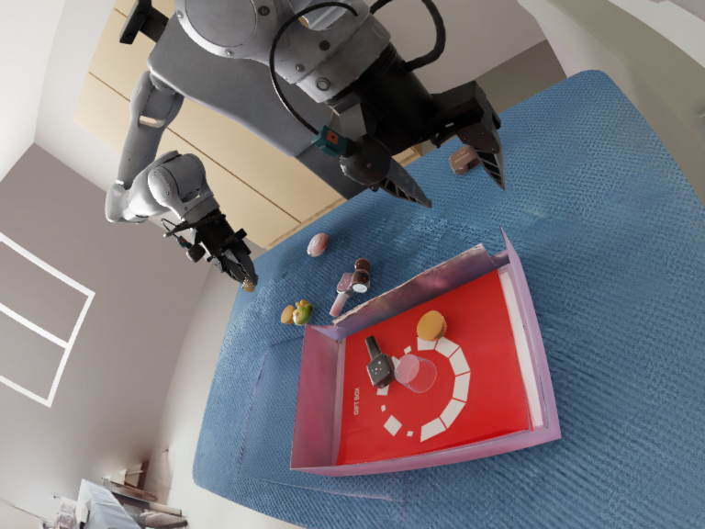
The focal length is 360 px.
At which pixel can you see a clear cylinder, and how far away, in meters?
(420, 374), 0.395 meters

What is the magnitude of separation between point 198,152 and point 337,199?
1010mm

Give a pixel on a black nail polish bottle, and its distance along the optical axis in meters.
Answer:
[381, 372], 0.450 meters

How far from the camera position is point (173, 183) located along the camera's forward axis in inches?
22.72

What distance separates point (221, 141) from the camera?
2108 millimetres

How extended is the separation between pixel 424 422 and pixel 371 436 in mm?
82

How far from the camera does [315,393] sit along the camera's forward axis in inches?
19.49

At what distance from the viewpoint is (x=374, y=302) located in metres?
0.511

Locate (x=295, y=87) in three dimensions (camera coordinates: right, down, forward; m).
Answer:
(-0.120, -0.368, 0.683)

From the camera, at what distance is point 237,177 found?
2363 mm

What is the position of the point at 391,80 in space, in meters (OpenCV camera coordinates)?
(0.027, -0.126, 0.224)

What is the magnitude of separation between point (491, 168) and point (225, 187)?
2.450 meters

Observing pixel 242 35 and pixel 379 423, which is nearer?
pixel 242 35

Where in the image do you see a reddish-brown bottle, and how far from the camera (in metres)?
(361, 275), 0.584 metres

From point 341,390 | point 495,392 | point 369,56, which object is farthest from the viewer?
point 341,390

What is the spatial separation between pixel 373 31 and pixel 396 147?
0.088 metres

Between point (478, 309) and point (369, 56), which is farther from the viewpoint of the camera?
point (478, 309)

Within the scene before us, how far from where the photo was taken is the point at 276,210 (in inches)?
102.23

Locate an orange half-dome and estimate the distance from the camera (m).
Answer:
(431,326), 0.433 m

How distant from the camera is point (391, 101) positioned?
0.231m

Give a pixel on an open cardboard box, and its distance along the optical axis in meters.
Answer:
(313,373), 0.510 meters

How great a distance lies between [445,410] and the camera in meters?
0.375
